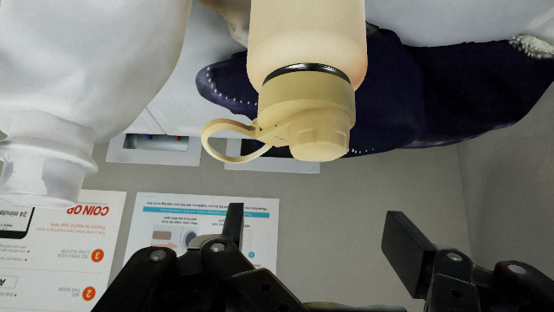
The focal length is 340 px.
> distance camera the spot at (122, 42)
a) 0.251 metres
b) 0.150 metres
a
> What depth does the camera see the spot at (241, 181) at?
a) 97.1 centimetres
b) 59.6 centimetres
a
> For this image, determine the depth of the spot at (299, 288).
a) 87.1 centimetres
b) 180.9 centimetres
a
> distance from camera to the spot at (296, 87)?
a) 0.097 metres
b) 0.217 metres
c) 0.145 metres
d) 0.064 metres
b
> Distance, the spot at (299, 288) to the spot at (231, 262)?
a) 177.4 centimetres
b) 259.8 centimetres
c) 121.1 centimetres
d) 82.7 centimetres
d
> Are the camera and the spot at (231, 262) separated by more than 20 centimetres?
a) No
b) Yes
a
